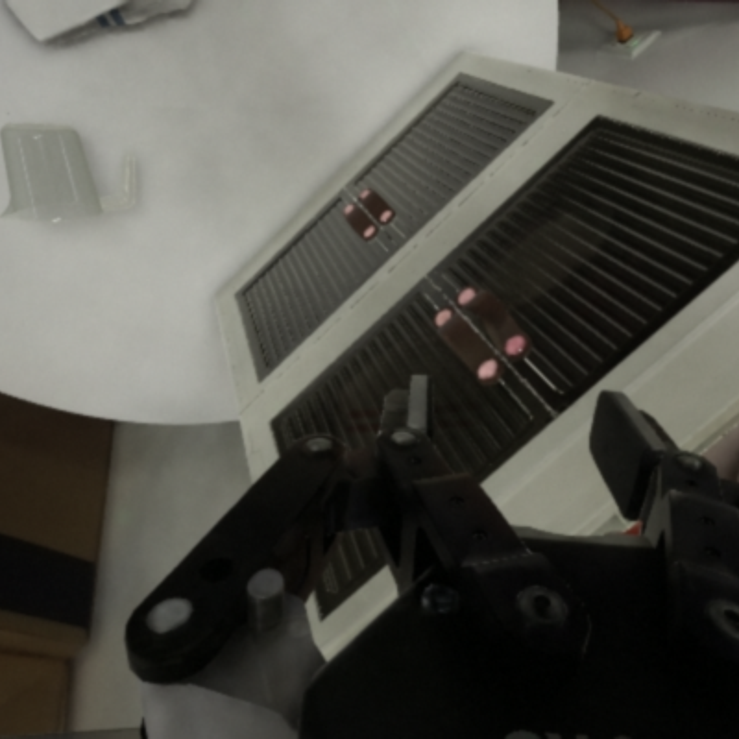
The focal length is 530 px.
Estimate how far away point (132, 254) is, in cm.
65.4
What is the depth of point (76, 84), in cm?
54.5
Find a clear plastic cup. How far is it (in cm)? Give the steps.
Position in the image: (71, 187)
Endpoints: (66, 124), (66, 221)
Span in pixels = 221 - 124 = 97 px
Actual span ≈ 9.4 cm
Depth = focal length * actual span / span in pixels = 530 * 9.4 / 97 = 51.4 cm
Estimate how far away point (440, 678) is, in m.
0.068
